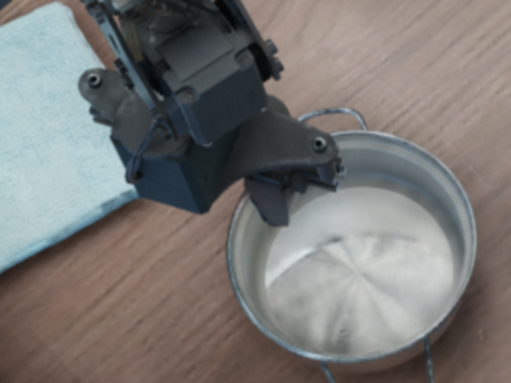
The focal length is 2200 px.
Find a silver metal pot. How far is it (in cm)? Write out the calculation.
Location: (408, 217)
Endpoints: (295, 356), (440, 160)
Span in the image = sqrt((440 - 295)^2 + (356 - 160)^2) = 244 px
Real span: about 10.0 cm
Distance = focal length * real span / span in the image = 2200 * 10.0 / 244 = 90.2 cm
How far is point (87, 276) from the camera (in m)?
0.908
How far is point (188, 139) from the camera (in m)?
0.752
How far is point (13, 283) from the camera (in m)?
0.910
